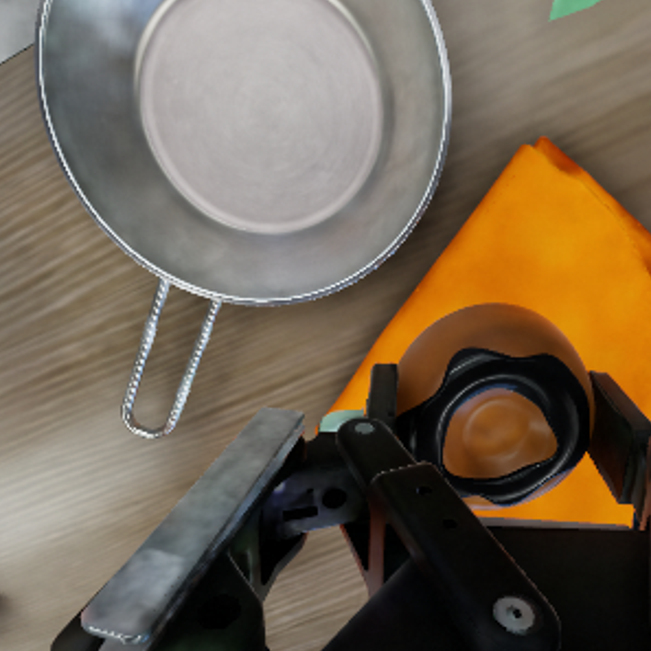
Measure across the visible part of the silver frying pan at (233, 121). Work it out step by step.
Physical size ~ 13.5 cm
Edge pixels: (77, 196), (451, 97)
Size in the image = sqrt((451 - 77)**2 + (196 - 97)**2) = 387 px
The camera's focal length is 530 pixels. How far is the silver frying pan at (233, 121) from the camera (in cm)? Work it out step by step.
Distance from the camera = focal length * physical size / size in the image = 530 * 13.5 / 387 = 18.5 cm
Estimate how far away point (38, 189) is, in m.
0.211
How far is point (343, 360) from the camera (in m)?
0.235
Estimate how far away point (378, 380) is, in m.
0.149
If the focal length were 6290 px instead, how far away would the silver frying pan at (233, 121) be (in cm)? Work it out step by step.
Distance from the camera = focal length * physical size / size in the image = 6290 * 13.5 / 387 = 219.4 cm
